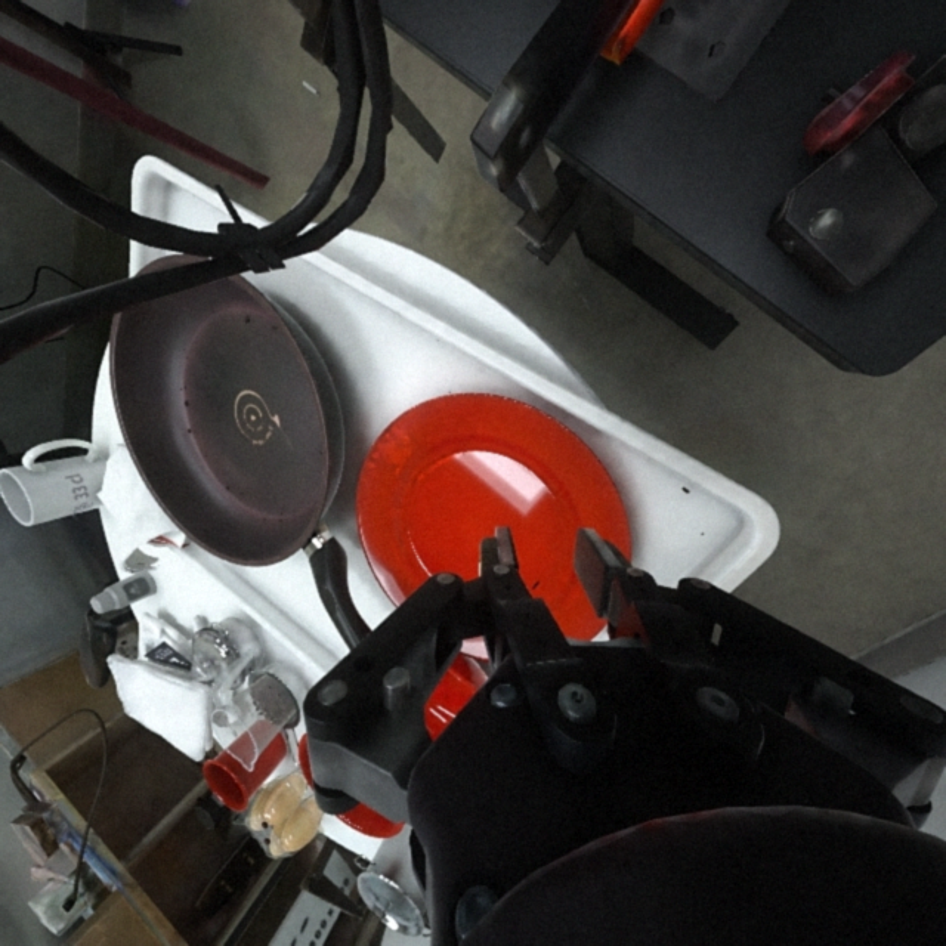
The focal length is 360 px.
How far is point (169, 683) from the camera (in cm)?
54.8
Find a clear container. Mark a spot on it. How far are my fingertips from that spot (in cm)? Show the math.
Where the fingertips would meet: pixel (541, 547), depth ≈ 16.9 cm
Clear container: pixel (240, 736), depth ≈ 50.1 cm
Ahead = object depth − fingertip depth = 50.1 − 16.9 = 33.2 cm
Right of the fingertips ≈ -35.1 cm
Down from the fingertips ≈ 32.8 cm
Straight-line distance = √(ahead² + right² + down²) = √(33.2² + (-35.1)² + 32.8²) = 58.4 cm
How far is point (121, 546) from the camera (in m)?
0.463
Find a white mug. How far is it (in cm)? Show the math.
Position in the image: (80, 476)
Edges: (44, 443), (64, 517)
Size in pixels = √((64 − 44)² + (517 − 443)²) = 77 px
True size ≈ 10.7 cm
Depth = focal length × true size ÷ size in pixels = 360 × 10.7 ÷ 77 = 50.0 cm
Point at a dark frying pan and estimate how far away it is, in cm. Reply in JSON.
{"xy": [209, 453], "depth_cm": 46.2}
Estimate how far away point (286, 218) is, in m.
0.095
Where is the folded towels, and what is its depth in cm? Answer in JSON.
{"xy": [148, 692], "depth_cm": 56.9}
